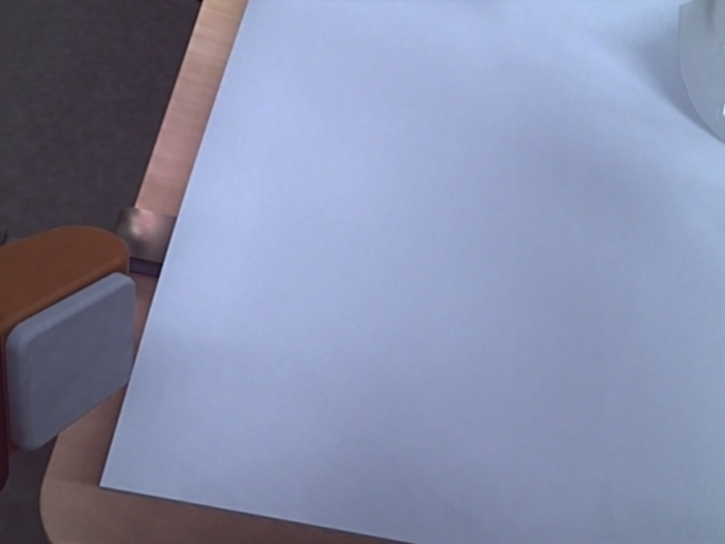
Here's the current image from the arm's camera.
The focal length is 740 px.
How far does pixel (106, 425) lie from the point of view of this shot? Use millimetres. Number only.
220

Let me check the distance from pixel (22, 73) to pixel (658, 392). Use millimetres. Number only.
1007

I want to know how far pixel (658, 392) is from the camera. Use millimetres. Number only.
259

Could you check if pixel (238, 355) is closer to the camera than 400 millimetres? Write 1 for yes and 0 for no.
1

